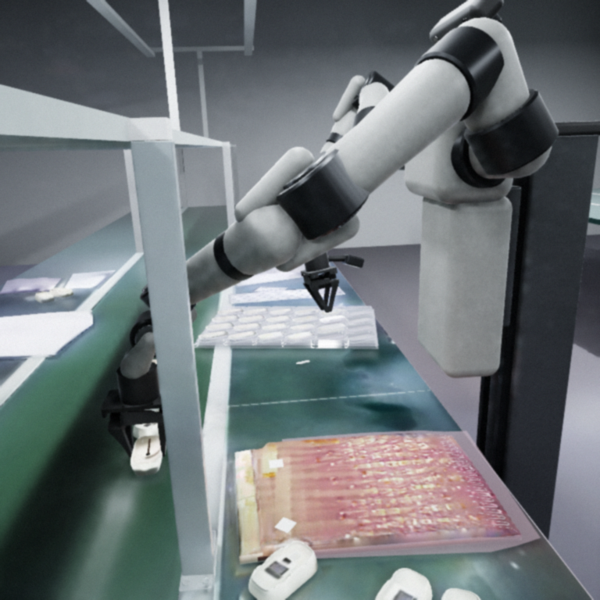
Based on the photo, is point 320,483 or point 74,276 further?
point 74,276

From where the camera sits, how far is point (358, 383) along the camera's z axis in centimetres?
104.4

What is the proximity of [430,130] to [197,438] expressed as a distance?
41.1cm

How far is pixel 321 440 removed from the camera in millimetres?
816

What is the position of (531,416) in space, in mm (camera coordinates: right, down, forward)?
(398, 199, 892)

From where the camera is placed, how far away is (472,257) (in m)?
0.77

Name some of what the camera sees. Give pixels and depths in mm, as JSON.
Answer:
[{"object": "white dotted strip", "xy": [255, 298], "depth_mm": 1645}, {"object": "grey metal post", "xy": [157, 237], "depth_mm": 474}]

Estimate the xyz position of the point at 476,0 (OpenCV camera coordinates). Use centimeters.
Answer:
(22.8, -38.7, 67.0)

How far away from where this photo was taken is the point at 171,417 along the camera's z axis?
0.53 meters

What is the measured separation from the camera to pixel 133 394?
737mm

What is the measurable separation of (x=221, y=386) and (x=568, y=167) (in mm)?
725

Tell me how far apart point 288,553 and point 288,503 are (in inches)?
3.44

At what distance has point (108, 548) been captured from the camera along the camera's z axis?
0.64 metres

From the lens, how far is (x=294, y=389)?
1.03m

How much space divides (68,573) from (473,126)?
717mm

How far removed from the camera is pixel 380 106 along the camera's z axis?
1.851ft

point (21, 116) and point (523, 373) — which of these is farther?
point (523, 373)

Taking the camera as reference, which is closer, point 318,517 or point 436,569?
point 436,569
